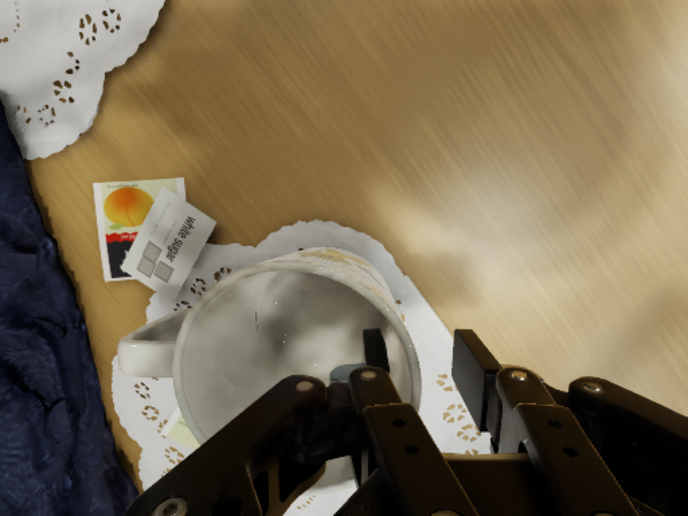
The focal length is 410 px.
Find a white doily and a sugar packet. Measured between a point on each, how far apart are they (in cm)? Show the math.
White doily: pixel (131, 38), depth ≈ 21.6 cm
Sugar packet: pixel (172, 237), depth ≈ 23.5 cm
Offset across the image ≈ 10.4 cm
Depth offset = 23.5 − 21.6 = 1.9 cm
Total distance = √(offset across the image² + depth offset²) = √(10.4² + 1.9²) = 10.6 cm
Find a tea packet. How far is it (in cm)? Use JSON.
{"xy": [116, 203], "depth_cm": 23.9}
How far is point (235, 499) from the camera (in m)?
0.075
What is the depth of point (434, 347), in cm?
23.7
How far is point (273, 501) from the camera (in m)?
0.098
